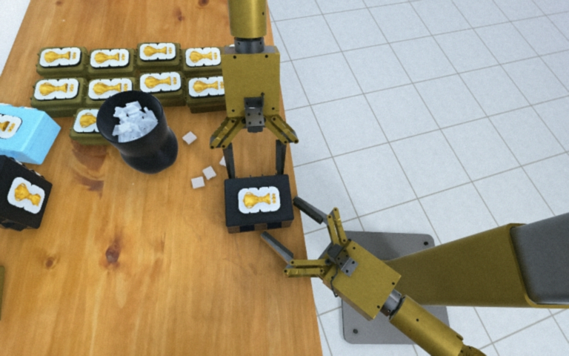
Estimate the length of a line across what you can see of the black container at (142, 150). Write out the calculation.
Physical size ≈ 9.5 cm
Edge pixels: (119, 149), (163, 110)
Size in the image = √((163 - 119)² + (149 - 110)²) = 59 px
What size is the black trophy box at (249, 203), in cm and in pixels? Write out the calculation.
Physical size ≈ 11.9 cm
Edge pixels: (225, 206), (291, 199)
Size in the image = √((291 - 225)² + (206 - 199)²) = 66 px
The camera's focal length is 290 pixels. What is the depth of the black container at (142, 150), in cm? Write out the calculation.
Distance from the camera = focal length × physical size / size in the image = 290 × 9.5 / 59 = 46.7 cm
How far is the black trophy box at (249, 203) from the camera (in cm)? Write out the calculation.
Distance from the camera = focal length × physical size / size in the image = 290 × 11.9 / 66 = 52.3 cm
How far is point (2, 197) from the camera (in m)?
0.436
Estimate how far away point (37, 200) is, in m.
0.494
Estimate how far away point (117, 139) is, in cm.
51.6
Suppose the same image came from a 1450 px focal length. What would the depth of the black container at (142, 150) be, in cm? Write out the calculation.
Distance from the camera = focal length × physical size / size in the image = 1450 × 9.5 / 59 = 233.5 cm
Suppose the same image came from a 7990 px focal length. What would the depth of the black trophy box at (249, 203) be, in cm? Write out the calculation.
Distance from the camera = focal length × physical size / size in the image = 7990 × 11.9 / 66 = 1440.6 cm
